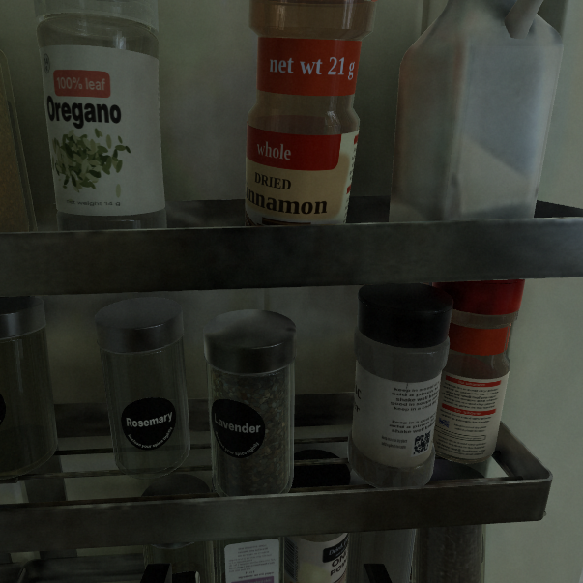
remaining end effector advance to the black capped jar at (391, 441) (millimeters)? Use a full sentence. The black capped jar at (391, 441) lies ahead of the gripper tips, along the gripper axis, by 74 mm.
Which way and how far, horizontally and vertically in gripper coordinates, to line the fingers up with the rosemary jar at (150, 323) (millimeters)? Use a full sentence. To line the gripper up with the rosemary jar at (150, 323) in its own frame, it should move 55 mm to the left and 74 mm up.
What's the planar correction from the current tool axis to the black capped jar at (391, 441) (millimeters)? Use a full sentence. The sideways and vertical offset from the gripper's axis to the black capped jar at (391, 441) is 63 mm to the right and 15 mm up.
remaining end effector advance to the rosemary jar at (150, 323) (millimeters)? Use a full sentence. The rosemary jar at (150, 323) lies ahead of the gripper tips, along the gripper axis, by 69 mm.
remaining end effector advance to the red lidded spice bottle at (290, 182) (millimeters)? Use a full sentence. The red lidded spice bottle at (290, 182) lies ahead of the gripper tips, along the gripper axis, by 19 mm.
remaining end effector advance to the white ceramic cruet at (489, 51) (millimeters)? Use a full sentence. The white ceramic cruet at (489, 51) lies ahead of the gripper tips, along the gripper axis, by 12 mm.
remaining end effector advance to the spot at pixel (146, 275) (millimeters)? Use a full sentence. The spot at pixel (146, 275) lies ahead of the gripper tips, along the gripper axis, by 27 mm.
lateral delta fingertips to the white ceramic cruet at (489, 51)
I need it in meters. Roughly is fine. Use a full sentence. In the left-right direction, the white ceramic cruet at (489, 51) is displaced from the claw by 0.08 m to the right.
